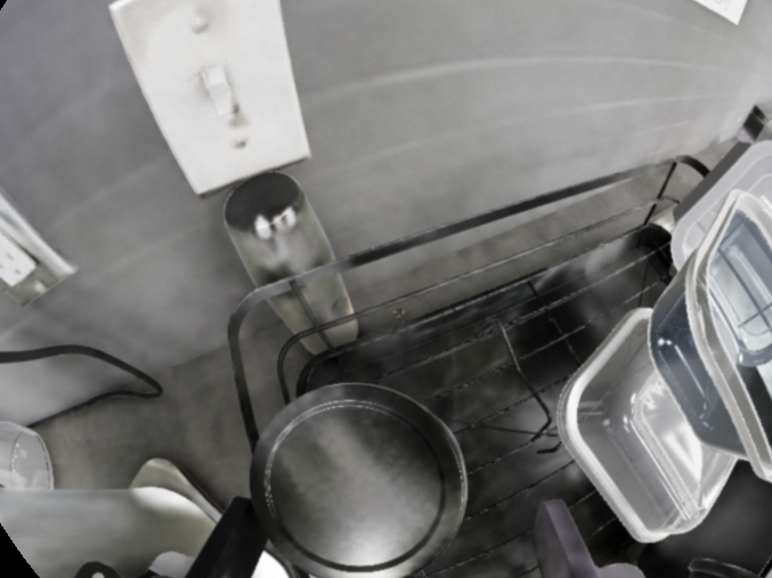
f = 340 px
In the plane perpendicular to the gripper's axis, the tool must move to align with the shiny rounded container near (278, 209) by 5.5 cm to the left and 9.5 cm up.
Compared with the fingertips, the clear food container near (770, 355) sits off to the side by 23.5 cm to the right.
The forward distance from the fingertips along the approach axis to the black cord near (149, 381) is 10.8 cm.
